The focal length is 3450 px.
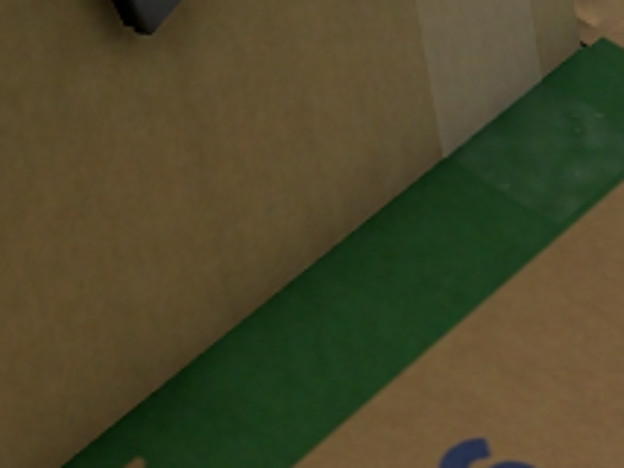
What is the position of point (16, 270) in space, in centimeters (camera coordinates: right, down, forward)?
(-6.6, 0.8, 77.2)

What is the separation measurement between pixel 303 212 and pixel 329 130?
0.021 meters

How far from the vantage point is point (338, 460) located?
80.7 cm

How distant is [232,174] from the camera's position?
32.54 inches

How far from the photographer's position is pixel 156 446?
2.638 ft

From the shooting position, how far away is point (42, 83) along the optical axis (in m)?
0.768

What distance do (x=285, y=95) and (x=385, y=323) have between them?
0.200 ft

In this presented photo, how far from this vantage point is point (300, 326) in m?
0.840

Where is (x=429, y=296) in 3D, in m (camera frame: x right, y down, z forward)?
(0.029, 0.016, 0.853)

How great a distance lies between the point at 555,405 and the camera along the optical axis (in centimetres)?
82.9

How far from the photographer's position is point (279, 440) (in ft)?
2.657

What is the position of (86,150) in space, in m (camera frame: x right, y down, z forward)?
(-0.051, -0.019, 0.783)

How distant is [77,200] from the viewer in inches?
30.87

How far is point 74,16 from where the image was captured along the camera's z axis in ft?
2.534

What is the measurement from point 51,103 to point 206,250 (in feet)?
0.230
